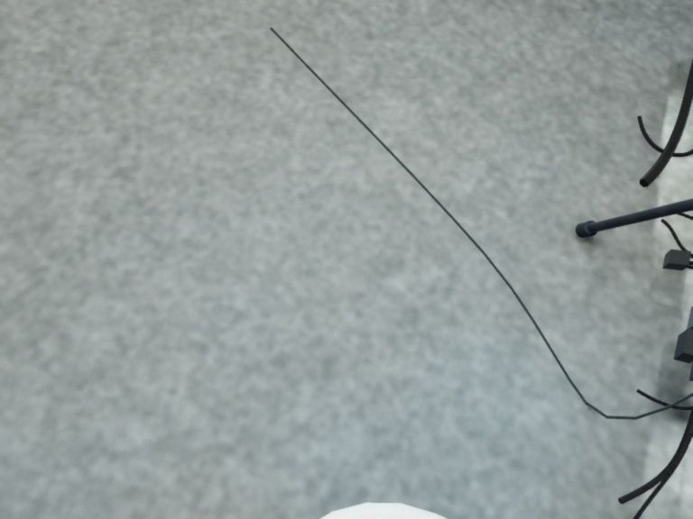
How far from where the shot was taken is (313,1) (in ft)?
4.734

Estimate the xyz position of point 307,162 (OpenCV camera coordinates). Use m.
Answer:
(-0.066, -0.164, 1.272)

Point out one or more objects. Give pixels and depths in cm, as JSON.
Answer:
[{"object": "light stand", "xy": [675, 207], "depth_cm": 102.8}]

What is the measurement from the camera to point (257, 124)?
1.297m

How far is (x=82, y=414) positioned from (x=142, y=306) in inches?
6.96

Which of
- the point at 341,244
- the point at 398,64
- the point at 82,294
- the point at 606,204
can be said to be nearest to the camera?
the point at 82,294

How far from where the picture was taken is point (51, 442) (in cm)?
102.2

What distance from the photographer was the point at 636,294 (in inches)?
48.10

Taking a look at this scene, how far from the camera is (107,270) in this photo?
3.756ft

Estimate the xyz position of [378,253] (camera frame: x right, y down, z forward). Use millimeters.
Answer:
(51, -9, 1207)

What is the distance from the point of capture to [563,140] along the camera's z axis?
1351 millimetres

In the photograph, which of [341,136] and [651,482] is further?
[341,136]

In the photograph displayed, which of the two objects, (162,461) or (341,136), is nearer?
(162,461)

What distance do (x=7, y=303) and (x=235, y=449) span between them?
0.403 metres

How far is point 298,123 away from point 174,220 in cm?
28.0

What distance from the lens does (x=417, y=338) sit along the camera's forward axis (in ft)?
3.762

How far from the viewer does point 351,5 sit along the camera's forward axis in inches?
57.00

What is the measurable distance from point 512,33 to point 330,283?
25.73 inches
